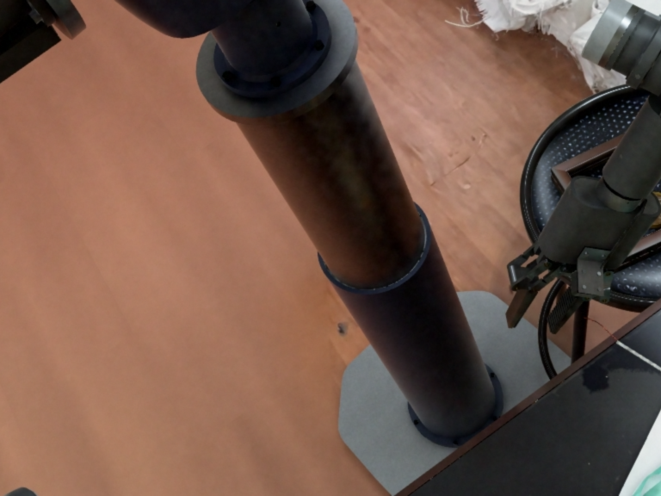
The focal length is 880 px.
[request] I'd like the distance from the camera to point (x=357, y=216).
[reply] Looks like 1.14 m.
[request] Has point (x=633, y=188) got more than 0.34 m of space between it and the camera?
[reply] Yes
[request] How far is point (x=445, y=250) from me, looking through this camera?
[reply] Depth: 2.20 m.
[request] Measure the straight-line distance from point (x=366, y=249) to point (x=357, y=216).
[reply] Best guess: 0.08 m.
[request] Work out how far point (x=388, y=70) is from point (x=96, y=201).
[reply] 0.95 m or so.
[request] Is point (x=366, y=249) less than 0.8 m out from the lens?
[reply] No
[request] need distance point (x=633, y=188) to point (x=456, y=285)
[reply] Around 1.35 m.
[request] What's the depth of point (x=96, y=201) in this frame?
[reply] The camera is 2.61 m from point (x=96, y=201).
